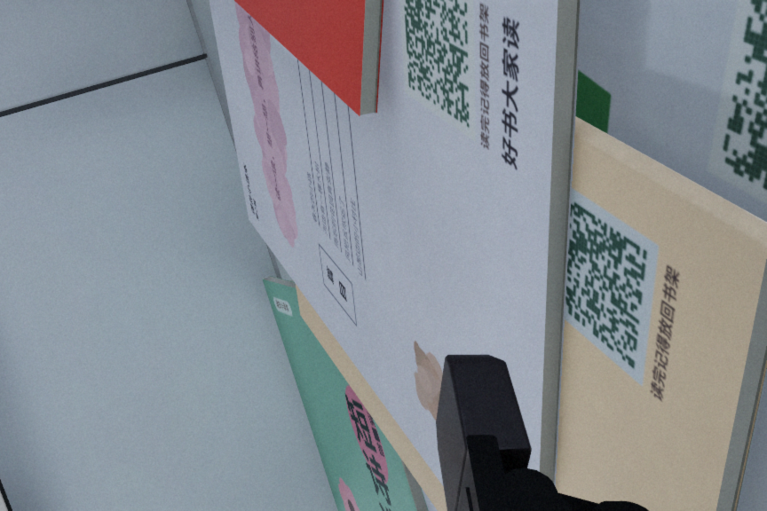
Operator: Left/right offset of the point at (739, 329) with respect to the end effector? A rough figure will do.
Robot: 8 cm to the right
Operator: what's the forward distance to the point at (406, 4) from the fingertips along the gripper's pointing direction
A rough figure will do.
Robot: 10 cm
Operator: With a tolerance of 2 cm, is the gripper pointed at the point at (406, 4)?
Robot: Nope
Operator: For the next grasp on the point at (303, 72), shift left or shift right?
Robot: Right
